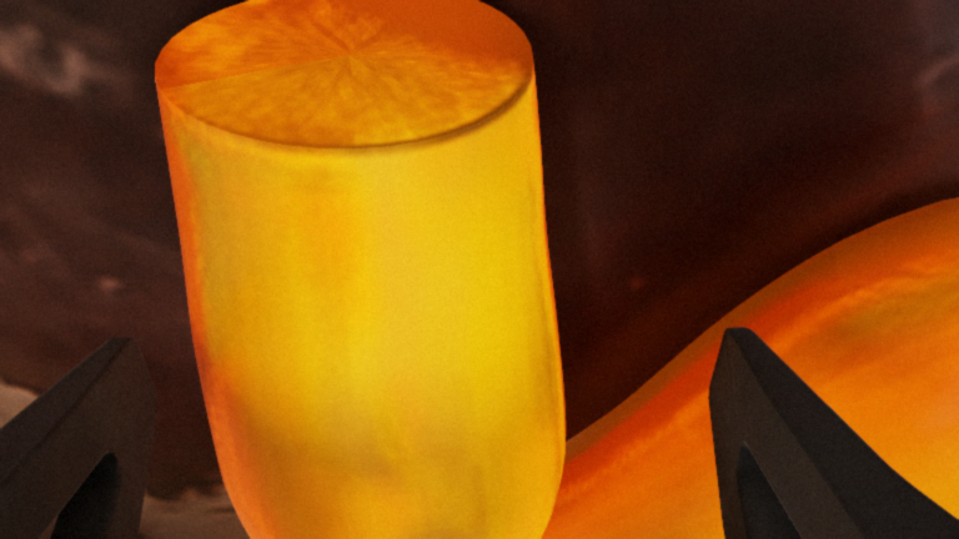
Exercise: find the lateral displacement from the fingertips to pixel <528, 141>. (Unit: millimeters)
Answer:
The lateral shift required before the jaws line up with pixel <528, 141> is 13 millimeters to the right.
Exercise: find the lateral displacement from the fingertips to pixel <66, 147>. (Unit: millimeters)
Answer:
The lateral shift required before the jaws line up with pixel <66, 147> is 60 millimeters to the left.
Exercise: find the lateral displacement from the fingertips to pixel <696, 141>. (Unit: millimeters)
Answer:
The lateral shift required before the jaws line up with pixel <696, 141> is 42 millimeters to the right.
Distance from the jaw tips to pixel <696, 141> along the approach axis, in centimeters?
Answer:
Along where the gripper points, the separation between its tips and pixel <696, 141> is 4.1 centimeters.
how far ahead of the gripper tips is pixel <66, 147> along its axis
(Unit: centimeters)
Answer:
The approach-axis offset between the TCP and pixel <66, 147> is 4.0 centimeters.
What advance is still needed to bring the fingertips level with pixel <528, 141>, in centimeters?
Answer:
The approach depth from the fingertips to pixel <528, 141> is about 0.9 centimeters.
